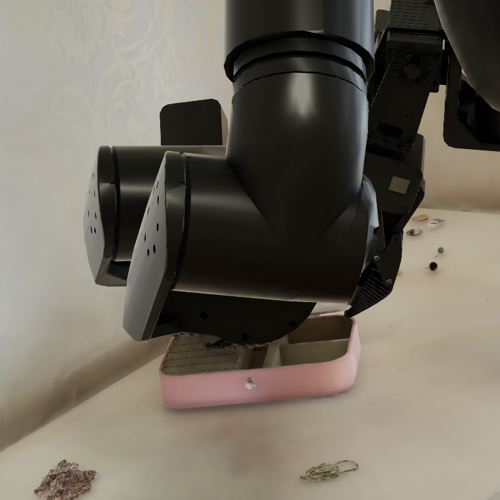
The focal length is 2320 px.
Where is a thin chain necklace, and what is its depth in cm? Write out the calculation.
Location: (320, 469)
Opposite edges: (299, 476), (357, 464)
Apparent span = √((357 − 299)² + (476 − 464)²) = 59 px
Actual span ≈ 4.5 cm
Distance = focal length × actual span / apparent span = 2320 × 4.5 / 59 = 176.9 cm
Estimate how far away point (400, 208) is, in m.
1.830
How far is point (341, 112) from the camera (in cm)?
125.8
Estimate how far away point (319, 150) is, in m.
1.251
